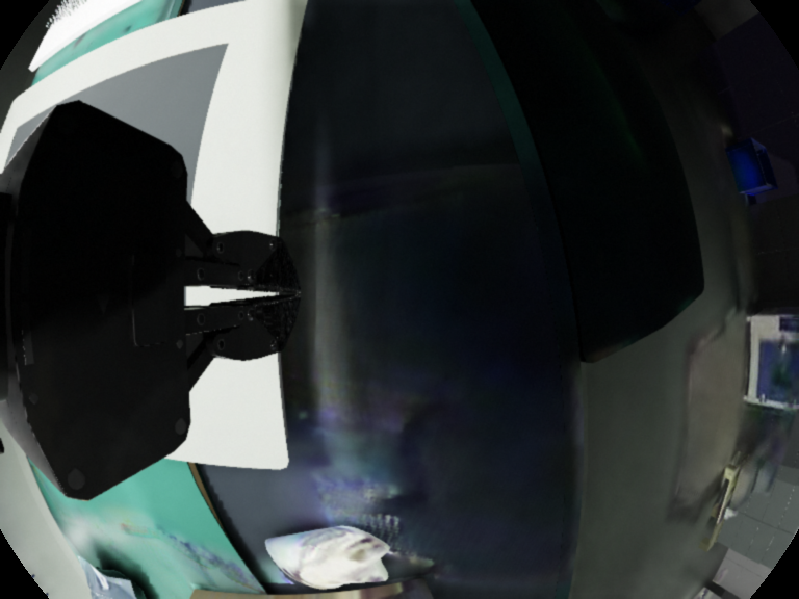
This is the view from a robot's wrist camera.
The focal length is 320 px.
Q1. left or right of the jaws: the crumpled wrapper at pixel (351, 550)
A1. right

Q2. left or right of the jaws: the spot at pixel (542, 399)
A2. right

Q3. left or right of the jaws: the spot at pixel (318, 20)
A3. left

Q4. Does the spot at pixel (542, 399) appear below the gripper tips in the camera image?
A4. yes

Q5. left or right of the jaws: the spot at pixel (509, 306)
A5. right

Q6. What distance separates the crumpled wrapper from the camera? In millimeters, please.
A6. roughly 233 millimetres

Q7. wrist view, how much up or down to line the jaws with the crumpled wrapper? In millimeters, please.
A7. down: 243 millimetres

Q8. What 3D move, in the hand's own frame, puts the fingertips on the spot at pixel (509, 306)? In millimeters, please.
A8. right: 163 millimetres, down: 13 millimetres, forward: 121 millimetres

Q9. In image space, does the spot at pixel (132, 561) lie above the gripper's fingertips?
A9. no

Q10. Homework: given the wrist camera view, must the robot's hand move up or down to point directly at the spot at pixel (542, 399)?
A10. down

